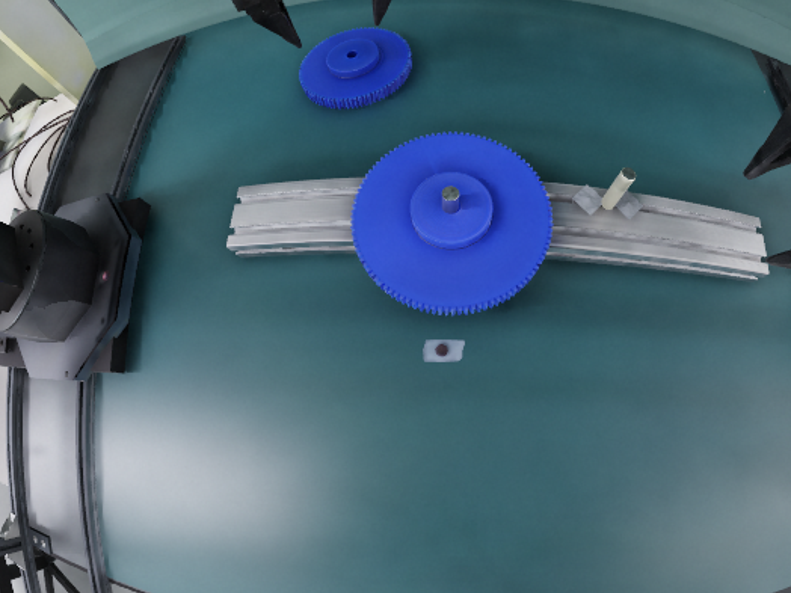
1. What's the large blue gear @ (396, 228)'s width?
Roughly 15.0 centimetres.
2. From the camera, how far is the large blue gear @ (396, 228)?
Roughly 29.6 centimetres.
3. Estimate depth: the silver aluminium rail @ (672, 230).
Roughly 31.5 centimetres.
